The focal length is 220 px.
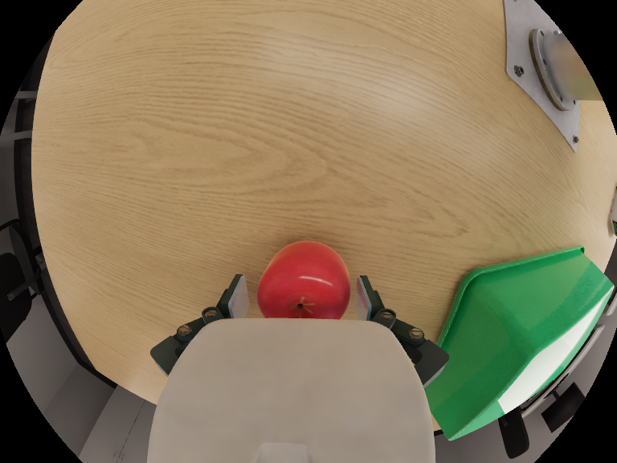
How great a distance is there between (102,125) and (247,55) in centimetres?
18.6

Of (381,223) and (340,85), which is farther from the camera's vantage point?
(381,223)

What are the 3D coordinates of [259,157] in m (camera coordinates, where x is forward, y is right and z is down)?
(0.177, -0.041, -0.062)

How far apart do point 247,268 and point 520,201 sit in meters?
0.33

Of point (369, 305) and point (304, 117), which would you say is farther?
point (304, 117)

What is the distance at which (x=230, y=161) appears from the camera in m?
0.18

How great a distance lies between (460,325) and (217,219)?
0.31 meters

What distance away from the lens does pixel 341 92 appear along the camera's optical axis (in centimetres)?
15.7

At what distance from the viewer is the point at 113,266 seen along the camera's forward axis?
8.58 inches

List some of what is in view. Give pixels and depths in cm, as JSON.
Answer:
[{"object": "green plastic bin", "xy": [544, 313], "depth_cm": 13.6}]

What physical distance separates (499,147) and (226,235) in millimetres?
301

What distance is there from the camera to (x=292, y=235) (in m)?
0.20

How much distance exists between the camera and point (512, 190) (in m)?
0.18

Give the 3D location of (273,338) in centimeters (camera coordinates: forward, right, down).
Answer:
(9.0, -1.5, 4.7)

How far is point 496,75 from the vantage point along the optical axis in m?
0.14

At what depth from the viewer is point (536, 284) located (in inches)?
6.85

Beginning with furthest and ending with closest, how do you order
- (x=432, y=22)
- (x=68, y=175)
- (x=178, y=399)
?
1. (x=68, y=175)
2. (x=432, y=22)
3. (x=178, y=399)

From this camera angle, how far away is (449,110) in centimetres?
15.7
